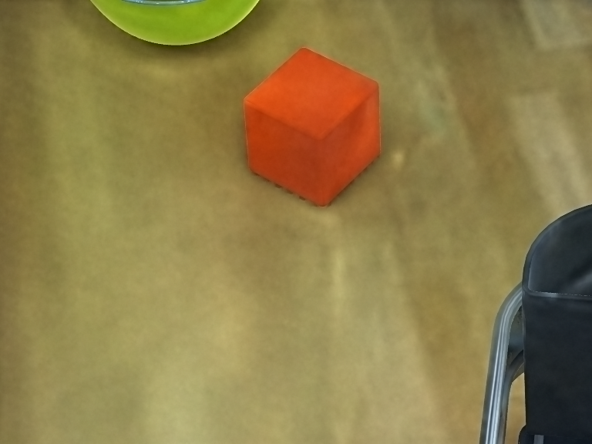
Estimate the true distance between the point at (267, 100) and the point at (514, 348).
Approx. 226 mm.
If I'm looking through this camera, how far away is the point at (299, 149)?
Approx. 1135 mm.
What depth would a depth sensor at the camera report for the point at (267, 100)?
Approx. 1138 mm.
How far is the point at (575, 395) from the point at (299, 149)?
Approx. 252 mm.
How do the point at (523, 431) and the point at (144, 15) compare, which is closer to the camera?
The point at (523, 431).
How far from the camera would you say the point at (575, 395) is?
Approx. 938 mm.
how far away is the point at (514, 348) from the camera in this shot
Approx. 978 mm.
Could you estimate how far the point at (257, 154) is from the camera?
Approx. 1161 mm.
